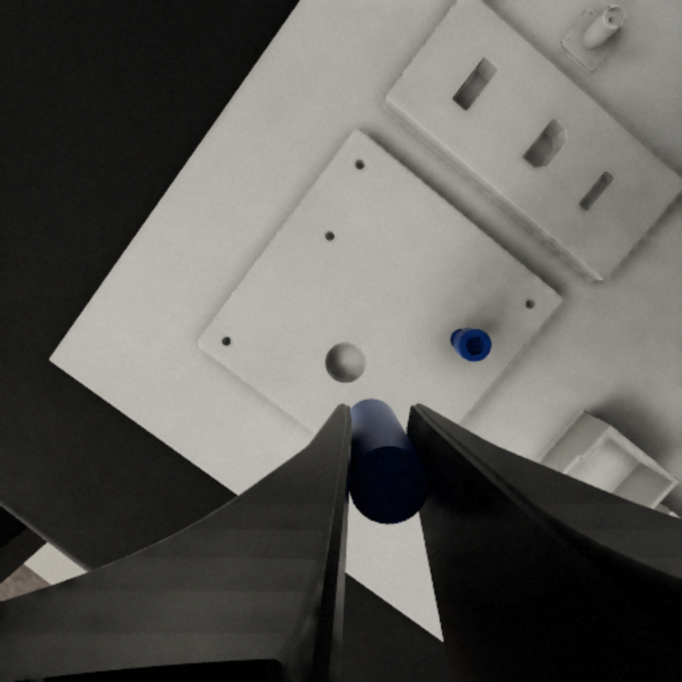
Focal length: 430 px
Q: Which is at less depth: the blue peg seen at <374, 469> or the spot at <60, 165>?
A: the blue peg seen at <374, 469>
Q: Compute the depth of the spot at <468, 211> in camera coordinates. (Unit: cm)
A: 18.3 cm
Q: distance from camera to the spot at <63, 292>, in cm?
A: 19.3 cm
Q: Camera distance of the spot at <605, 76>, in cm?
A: 17.6 cm
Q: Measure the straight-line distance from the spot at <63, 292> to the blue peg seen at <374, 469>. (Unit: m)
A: 0.176 m
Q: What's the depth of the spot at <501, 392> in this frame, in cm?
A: 19.3 cm
